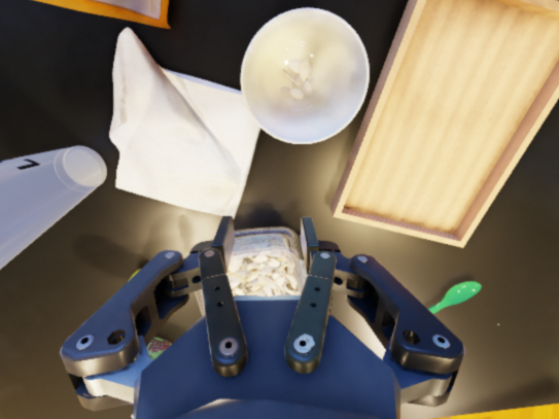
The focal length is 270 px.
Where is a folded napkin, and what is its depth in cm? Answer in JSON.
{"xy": [186, 148], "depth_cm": 33.1}
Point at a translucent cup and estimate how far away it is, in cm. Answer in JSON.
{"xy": [46, 190], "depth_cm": 24.9}
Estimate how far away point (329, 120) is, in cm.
27.1
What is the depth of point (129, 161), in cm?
34.2
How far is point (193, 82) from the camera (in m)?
0.304
